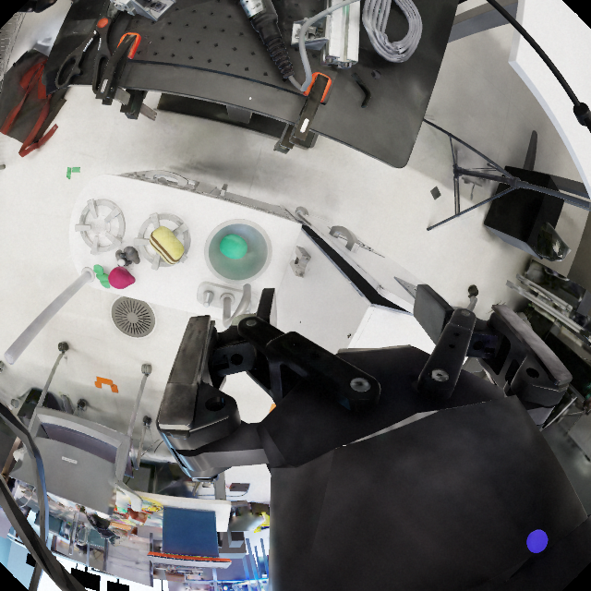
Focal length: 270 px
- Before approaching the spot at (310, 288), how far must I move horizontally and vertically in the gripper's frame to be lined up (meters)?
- 0.003 meters to the left, then 0.133 meters down
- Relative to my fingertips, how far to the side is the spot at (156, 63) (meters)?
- 0.212 meters to the left
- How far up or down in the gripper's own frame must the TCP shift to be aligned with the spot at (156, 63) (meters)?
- 0.245 meters up
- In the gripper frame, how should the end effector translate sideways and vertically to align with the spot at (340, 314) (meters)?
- 0.031 meters to the right, then 0.114 meters down
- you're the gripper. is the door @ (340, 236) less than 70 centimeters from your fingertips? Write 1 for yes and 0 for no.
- 1
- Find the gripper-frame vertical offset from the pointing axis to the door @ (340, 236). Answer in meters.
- 0.062 meters down
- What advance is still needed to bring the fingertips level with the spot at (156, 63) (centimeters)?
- 18.4 centimeters
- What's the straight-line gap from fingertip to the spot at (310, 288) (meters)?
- 0.331 meters
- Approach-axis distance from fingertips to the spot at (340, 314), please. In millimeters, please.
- 173 millimeters
